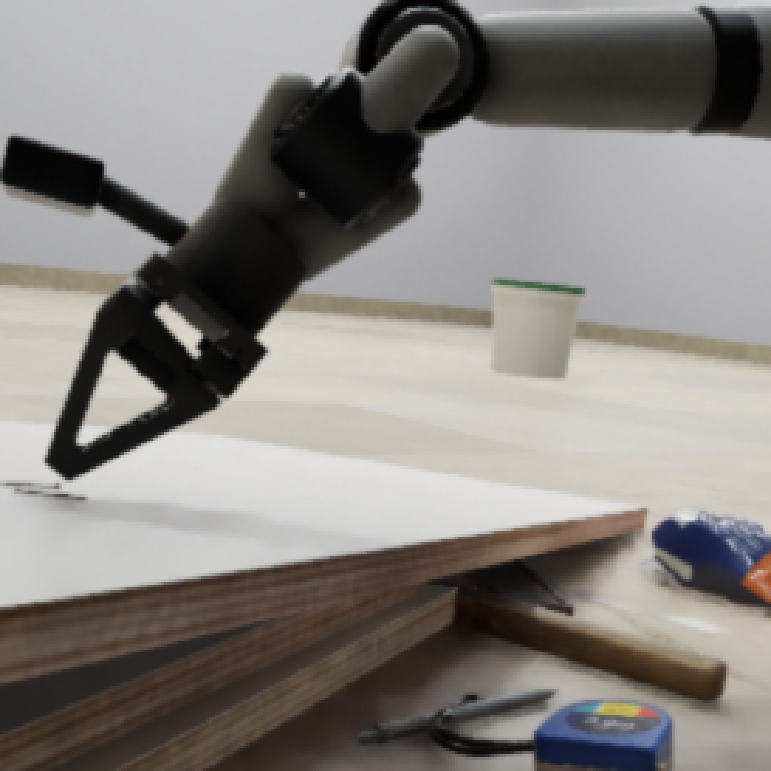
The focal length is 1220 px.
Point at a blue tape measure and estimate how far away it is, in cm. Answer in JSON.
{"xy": [611, 758], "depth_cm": 53.7}
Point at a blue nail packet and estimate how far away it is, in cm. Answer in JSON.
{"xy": [724, 549], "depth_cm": 97.1}
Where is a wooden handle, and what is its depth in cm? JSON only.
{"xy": [645, 662], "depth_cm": 72.5}
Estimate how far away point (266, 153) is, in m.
0.555
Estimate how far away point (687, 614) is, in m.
0.917
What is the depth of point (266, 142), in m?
0.554
